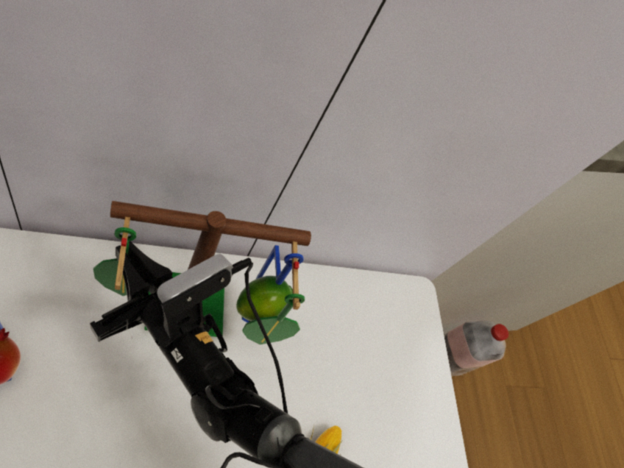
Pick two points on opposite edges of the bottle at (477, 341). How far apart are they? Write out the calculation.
True size ≈ 16.5 cm
Edges: (473, 320), (482, 366)
Size in pixels = √((482 - 473)² + (366 - 320)²) = 47 px
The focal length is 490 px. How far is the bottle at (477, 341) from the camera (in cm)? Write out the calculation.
Depth = focal length × true size / size in pixels = 490 × 16.5 / 47 = 172.0 cm
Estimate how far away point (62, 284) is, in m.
0.805
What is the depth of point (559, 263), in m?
1.331
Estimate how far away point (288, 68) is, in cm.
55.1
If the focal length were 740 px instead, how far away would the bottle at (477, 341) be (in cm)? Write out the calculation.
Depth = focal length × true size / size in pixels = 740 × 16.5 / 47 = 259.8 cm
